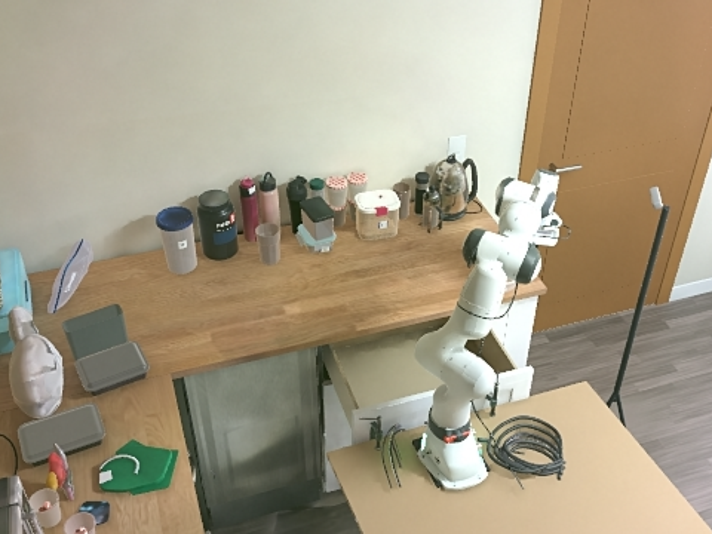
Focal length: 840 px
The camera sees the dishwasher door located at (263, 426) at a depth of 2.9 meters.
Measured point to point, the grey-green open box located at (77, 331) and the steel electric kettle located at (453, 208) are 1.4 meters apart.
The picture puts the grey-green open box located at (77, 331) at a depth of 2.5 meters.
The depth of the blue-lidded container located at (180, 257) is 2.9 meters.
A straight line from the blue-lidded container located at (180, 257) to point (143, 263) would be 0.2 meters long.
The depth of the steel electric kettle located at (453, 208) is 3.1 meters.
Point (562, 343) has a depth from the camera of 3.9 meters.
